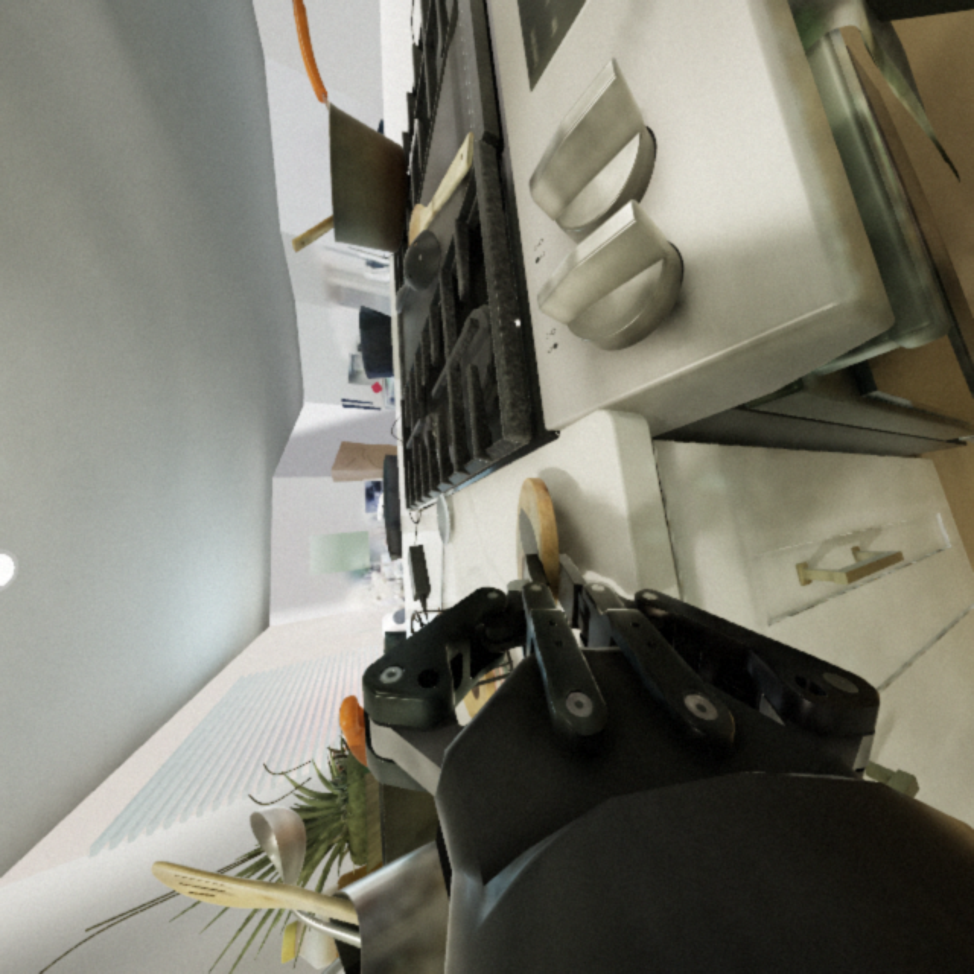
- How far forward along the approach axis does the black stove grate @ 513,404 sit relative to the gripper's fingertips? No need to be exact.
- Around 2 inches forward.
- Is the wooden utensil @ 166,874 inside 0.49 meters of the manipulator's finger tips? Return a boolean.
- True
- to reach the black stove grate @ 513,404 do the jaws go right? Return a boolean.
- False
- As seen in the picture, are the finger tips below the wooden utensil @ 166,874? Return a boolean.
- False.
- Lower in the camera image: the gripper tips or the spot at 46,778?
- In the camera image, the spot at 46,778 appears lower than the gripper tips.
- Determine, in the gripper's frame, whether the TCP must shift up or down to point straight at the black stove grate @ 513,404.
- Shift up.
